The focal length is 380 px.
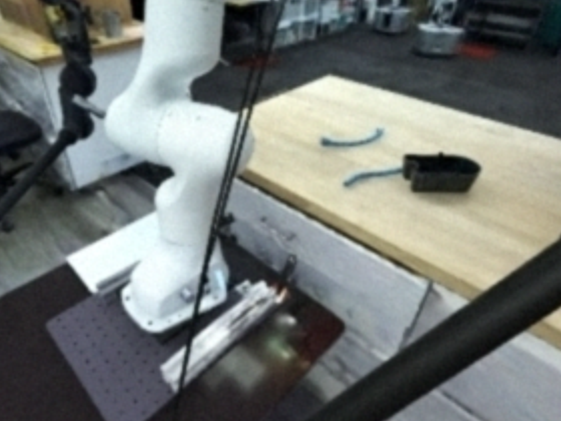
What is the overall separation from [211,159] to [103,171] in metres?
2.018

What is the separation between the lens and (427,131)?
1.267m

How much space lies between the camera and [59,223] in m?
2.050

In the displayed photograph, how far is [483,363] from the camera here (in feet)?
2.677

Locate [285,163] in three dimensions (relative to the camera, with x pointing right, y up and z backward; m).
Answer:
(0.008, 0.132, -1.055)

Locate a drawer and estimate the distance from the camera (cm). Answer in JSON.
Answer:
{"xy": [313, 245], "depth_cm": 97.6}

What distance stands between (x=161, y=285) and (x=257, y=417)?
27.9cm

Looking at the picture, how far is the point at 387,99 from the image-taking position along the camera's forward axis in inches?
58.06

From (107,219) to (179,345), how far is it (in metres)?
1.606

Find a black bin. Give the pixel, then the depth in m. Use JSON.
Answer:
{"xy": [461, 177], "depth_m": 0.951}

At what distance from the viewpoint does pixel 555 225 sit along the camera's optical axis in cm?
91.1

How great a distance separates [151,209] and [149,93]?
1.777m

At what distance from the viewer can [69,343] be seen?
71.4 cm

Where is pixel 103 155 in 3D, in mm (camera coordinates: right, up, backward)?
(-1088, 338, -2226)

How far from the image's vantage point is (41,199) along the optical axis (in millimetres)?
2207

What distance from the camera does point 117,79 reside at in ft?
6.835

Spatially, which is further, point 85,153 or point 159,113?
point 85,153

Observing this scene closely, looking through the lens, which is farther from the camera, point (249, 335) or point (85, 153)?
point (85, 153)

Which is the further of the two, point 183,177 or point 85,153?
point 85,153
